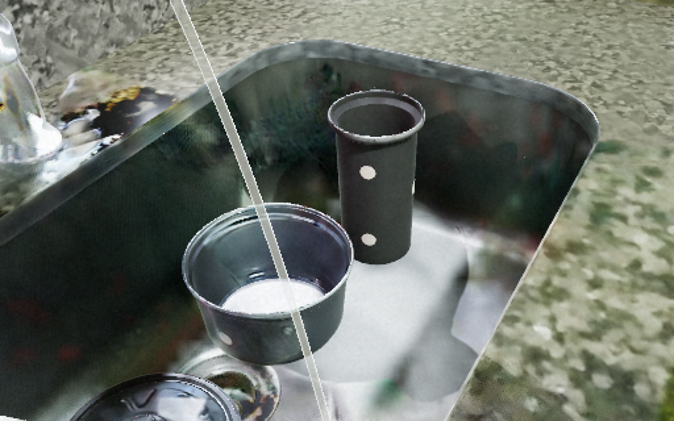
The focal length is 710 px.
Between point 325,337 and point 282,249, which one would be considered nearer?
point 325,337

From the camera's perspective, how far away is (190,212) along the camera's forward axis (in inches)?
24.65

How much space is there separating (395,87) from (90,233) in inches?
11.77

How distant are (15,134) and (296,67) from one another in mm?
270

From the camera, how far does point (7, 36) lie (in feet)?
1.543

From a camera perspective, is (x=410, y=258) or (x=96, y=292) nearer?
(x=96, y=292)

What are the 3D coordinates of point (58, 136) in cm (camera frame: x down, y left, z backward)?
(-5.5, 20.6, -52.8)

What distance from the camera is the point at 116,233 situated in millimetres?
553

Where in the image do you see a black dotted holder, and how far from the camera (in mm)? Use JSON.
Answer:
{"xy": [383, 163], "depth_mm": 587}

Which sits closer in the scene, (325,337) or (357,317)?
(325,337)

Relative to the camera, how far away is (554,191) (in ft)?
2.008

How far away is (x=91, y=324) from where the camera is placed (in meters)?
0.555

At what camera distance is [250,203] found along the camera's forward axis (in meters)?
0.706

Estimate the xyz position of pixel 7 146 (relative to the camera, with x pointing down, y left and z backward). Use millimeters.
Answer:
(-45, 234, -506)

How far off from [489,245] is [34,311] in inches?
15.76

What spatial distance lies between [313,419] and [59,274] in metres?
0.213

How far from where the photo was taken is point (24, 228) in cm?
47.4

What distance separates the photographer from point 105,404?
533mm
